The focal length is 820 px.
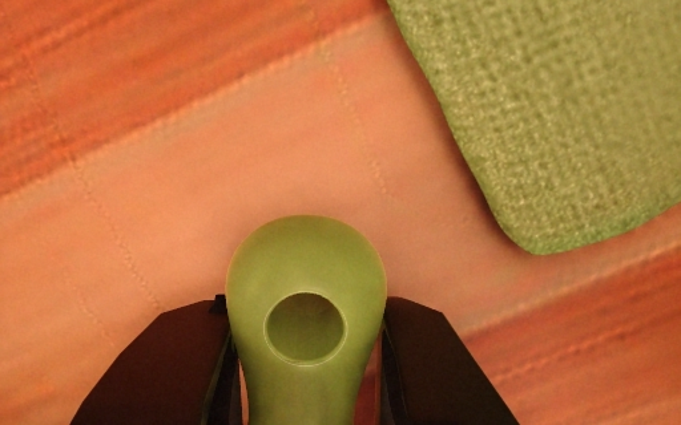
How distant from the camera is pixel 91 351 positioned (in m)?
0.149

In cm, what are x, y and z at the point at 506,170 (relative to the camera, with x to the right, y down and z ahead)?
(2.6, -0.6, 12.6)

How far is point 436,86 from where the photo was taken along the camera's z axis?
12.1cm

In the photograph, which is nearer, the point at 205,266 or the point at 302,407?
the point at 302,407

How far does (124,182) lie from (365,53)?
0.045m

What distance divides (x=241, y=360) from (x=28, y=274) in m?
0.053

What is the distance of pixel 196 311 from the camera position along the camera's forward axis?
0.114 m

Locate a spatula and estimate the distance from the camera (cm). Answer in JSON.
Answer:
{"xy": [302, 360], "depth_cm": 10.6}

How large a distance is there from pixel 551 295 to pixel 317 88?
55mm

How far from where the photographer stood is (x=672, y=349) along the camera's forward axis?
0.149 metres

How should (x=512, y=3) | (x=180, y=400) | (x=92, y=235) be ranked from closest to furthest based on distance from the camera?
(x=180, y=400) < (x=512, y=3) < (x=92, y=235)

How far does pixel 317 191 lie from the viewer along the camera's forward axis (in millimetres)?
136

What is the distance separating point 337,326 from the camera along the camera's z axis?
0.108 m

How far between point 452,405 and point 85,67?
0.254 ft

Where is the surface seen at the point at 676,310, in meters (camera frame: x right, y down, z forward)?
(0.060, 0.017, 0.145)

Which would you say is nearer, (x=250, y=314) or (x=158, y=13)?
(x=250, y=314)

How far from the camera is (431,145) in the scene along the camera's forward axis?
133 millimetres

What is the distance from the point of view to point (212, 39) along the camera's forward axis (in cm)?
12.6
